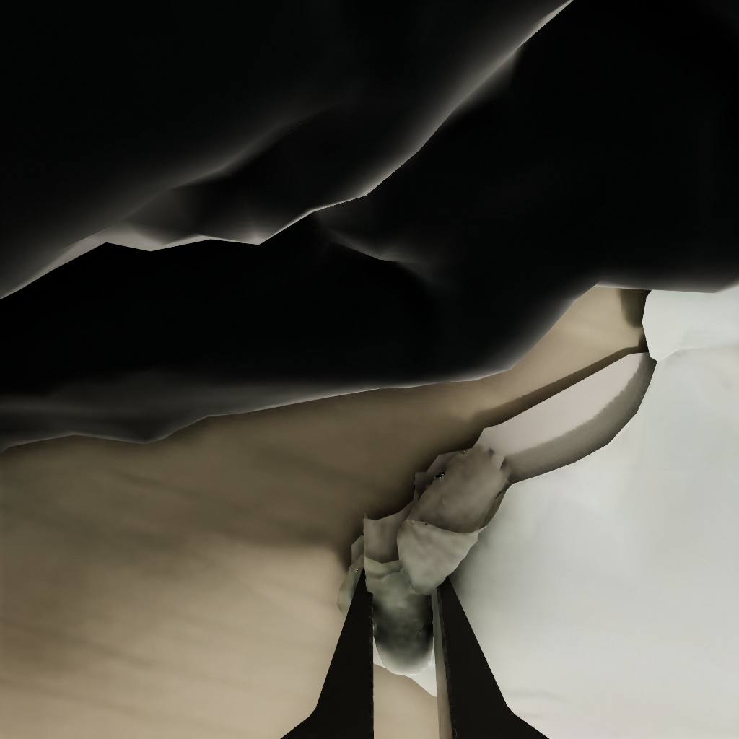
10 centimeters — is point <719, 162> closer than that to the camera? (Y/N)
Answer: Y.
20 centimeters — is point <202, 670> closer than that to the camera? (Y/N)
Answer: Y.
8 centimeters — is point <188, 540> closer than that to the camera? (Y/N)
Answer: N.
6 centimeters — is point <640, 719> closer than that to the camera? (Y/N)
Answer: N.
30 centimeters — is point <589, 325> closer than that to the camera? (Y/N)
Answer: Y.
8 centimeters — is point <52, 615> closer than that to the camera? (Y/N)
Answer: N.
